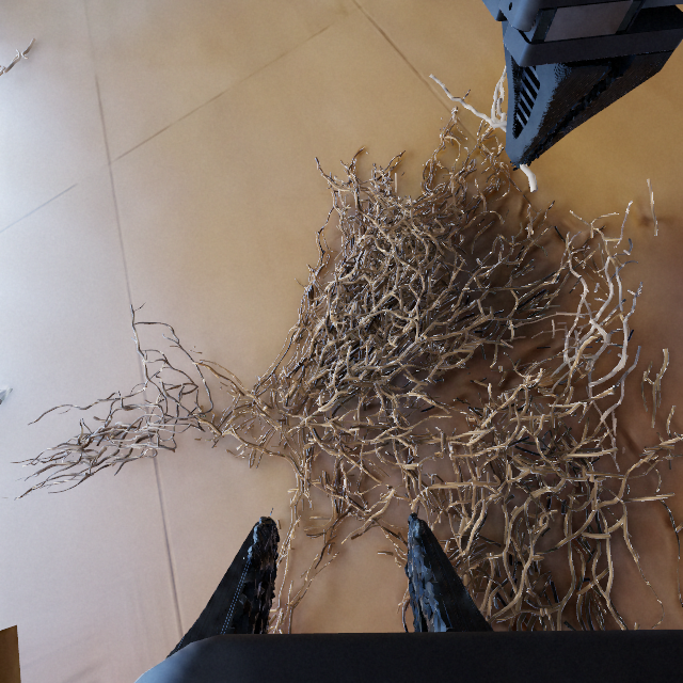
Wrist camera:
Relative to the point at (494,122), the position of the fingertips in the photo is lower.
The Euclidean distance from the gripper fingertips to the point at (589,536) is 34.4 centimetres.
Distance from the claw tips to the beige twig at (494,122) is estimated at 25.4 centimetres.
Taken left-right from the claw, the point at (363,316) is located 2.5 centimetres right.
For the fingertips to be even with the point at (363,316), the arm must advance 33.0 centimetres.
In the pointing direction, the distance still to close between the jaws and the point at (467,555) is 13.7 centimetres.
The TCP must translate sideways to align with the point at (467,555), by 11.9 centimetres right.
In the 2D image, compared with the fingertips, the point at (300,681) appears lower.
